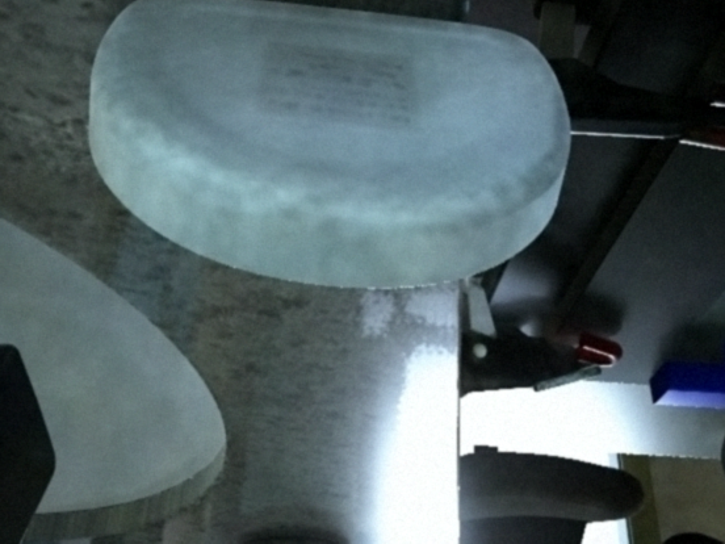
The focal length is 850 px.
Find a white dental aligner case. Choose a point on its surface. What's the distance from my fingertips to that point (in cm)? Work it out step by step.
Where the fingertips would meet: pixel (393, 333), depth ≈ 11.4 cm
White dental aligner case: pixel (351, 188), depth ≈ 11.2 cm
Forward = object depth - fingertip depth = 11.2 - 11.4 = -0.2 cm
Right of the fingertips ≈ -0.6 cm
Down from the fingertips ≈ -1.9 cm
Straight-line distance = √(forward² + right² + down²) = √((-0.2)² + (-0.6)² + (-1.9)²) = 2.0 cm
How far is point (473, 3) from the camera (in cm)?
130.4
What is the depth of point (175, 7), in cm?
14.8
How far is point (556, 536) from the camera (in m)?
1.74
